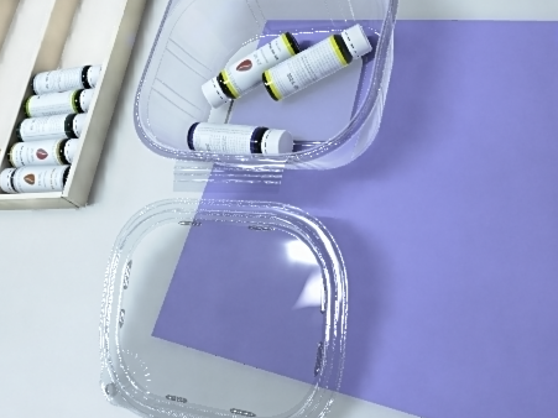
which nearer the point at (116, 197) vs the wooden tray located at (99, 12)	the point at (116, 197)
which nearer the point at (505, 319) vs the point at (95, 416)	the point at (505, 319)
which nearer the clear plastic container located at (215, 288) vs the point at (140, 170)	the clear plastic container located at (215, 288)
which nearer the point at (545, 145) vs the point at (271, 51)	the point at (545, 145)
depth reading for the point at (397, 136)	50.4 cm
